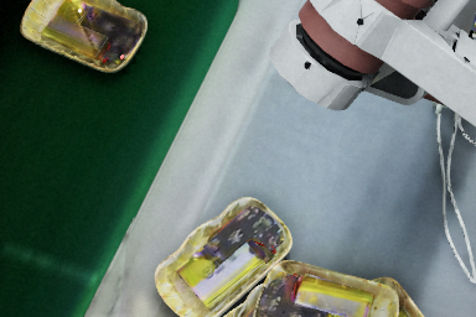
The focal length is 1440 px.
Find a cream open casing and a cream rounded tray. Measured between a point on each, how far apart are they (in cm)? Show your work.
Cream open casing: at (105, 30), depth ~ 112.0 cm
Cream rounded tray: at (205, 266), depth ~ 101.5 cm
Difference across the image ~ 19.4 cm
Depth difference = 112.0 - 101.5 = 10.5 cm
Total distance = sqrt(difference across the image**2 + depth difference**2) = sqrt(19.4**2 + 10.5**2) = 22.1 cm
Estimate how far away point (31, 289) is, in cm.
104.3
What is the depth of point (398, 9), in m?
0.640
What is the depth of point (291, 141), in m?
1.075
